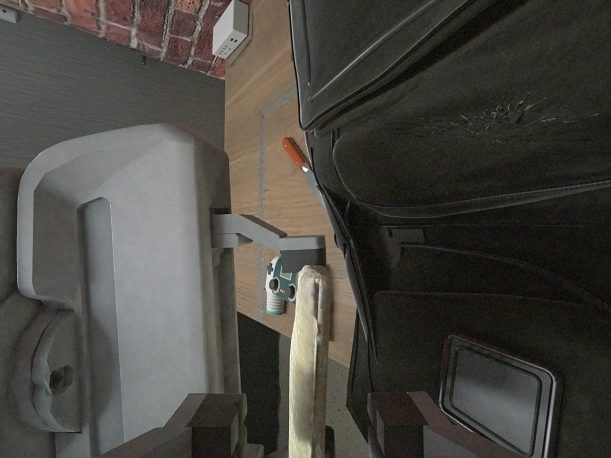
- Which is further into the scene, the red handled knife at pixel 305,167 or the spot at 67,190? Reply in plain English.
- The red handled knife at pixel 305,167 is more distant.
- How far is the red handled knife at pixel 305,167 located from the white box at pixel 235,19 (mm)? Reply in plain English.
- Just about 458 mm.
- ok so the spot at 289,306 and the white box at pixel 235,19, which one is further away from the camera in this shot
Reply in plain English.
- Probably the white box at pixel 235,19.
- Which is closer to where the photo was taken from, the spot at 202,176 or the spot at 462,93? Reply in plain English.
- Should be the spot at 202,176.
